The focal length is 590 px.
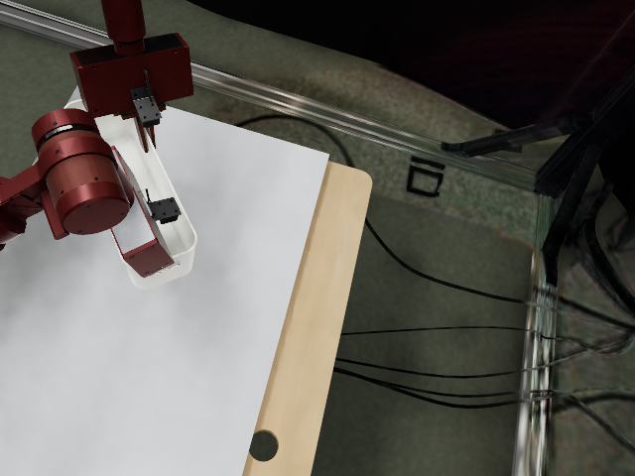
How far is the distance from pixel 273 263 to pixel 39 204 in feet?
1.712

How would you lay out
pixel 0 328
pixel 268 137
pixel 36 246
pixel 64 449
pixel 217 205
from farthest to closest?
pixel 268 137, pixel 217 205, pixel 36 246, pixel 0 328, pixel 64 449

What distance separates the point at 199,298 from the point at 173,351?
0.316 feet

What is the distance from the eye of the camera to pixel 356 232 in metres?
1.102

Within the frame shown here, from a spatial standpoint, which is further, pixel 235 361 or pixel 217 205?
pixel 217 205

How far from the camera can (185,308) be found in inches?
37.81

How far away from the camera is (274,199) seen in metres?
1.081

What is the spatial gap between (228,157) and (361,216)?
0.275 meters

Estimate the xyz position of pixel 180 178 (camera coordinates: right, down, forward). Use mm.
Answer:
(-250, -107, 1067)

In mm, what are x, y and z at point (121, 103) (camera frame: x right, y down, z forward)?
(-257, -176, 769)

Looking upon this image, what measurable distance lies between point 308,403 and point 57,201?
0.574m

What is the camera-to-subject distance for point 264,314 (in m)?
0.979

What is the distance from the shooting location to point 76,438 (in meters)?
0.848

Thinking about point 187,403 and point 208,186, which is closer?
point 187,403

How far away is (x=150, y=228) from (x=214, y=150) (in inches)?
18.54

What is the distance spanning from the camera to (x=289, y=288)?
100.7 cm

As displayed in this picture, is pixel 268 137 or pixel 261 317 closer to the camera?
pixel 261 317

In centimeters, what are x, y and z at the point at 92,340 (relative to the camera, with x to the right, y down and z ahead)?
(-34.9, 16.0, 91.3)

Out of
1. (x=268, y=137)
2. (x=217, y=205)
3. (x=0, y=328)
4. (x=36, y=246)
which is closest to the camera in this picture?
(x=0, y=328)

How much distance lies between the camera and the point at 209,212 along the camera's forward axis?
1047 millimetres

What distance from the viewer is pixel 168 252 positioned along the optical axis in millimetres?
705

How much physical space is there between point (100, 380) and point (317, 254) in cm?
41.8

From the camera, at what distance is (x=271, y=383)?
95.0 centimetres
